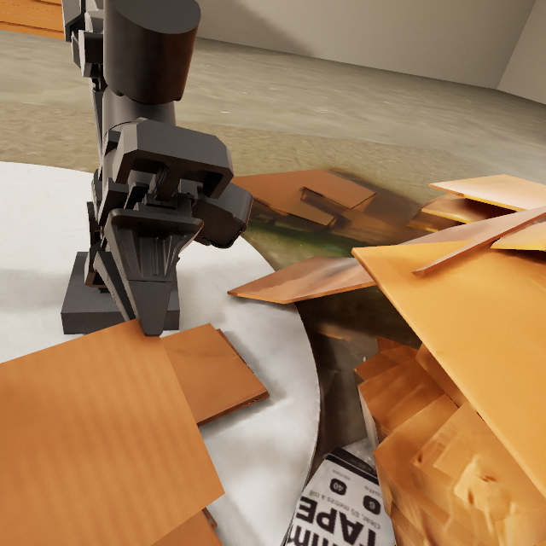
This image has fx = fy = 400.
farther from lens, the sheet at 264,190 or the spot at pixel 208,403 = sheet at 264,190
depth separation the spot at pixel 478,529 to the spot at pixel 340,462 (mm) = 106
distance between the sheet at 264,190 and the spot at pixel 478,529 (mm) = 877
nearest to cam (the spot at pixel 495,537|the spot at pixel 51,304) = spot at pixel 495,537
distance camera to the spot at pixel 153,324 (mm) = 251
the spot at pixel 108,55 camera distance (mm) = 258
